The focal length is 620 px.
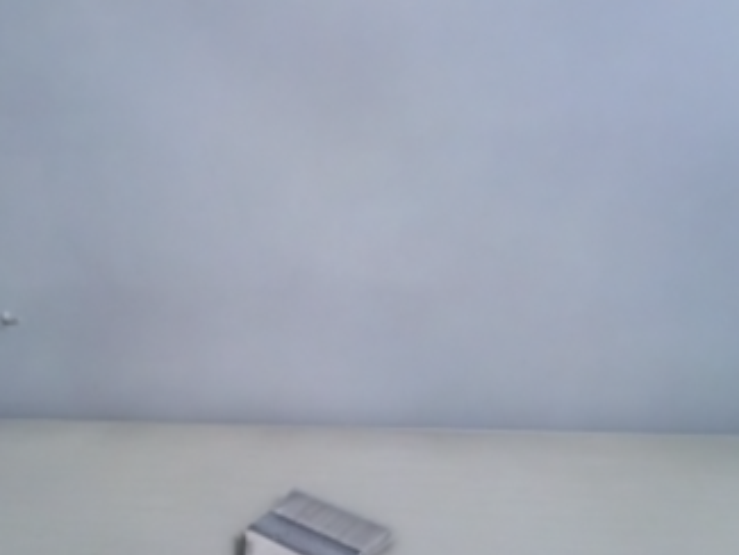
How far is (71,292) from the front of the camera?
629 mm

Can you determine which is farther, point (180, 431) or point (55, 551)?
point (180, 431)

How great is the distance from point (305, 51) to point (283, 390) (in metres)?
0.335

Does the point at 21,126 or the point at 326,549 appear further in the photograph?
the point at 21,126

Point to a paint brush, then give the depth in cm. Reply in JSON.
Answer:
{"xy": [278, 542], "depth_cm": 45.3}

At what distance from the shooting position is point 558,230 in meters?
0.597

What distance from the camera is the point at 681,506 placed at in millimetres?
527

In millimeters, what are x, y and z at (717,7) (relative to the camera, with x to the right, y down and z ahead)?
(276, -214, 549)

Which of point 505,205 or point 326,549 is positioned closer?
point 326,549

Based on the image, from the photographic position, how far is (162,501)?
52.0 centimetres

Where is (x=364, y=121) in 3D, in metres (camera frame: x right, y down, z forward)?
(-0.008, -0.140, 0.578)

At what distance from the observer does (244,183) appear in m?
0.595

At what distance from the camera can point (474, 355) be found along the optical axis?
63.0cm

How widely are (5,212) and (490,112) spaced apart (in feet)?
1.609

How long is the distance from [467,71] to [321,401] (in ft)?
1.147

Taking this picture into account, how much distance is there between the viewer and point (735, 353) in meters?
0.620

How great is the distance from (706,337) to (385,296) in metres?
0.303

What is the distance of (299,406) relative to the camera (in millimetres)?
651
